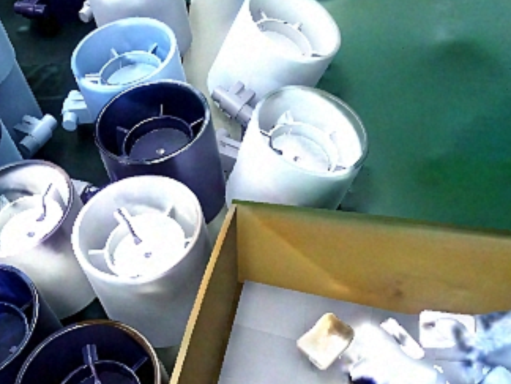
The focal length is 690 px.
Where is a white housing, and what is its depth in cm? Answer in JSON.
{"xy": [292, 19], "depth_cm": 38.9}
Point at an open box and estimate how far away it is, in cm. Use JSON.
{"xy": [306, 248], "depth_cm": 29.1}
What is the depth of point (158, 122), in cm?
34.6
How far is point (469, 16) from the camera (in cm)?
43.2
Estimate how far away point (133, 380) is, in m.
0.270
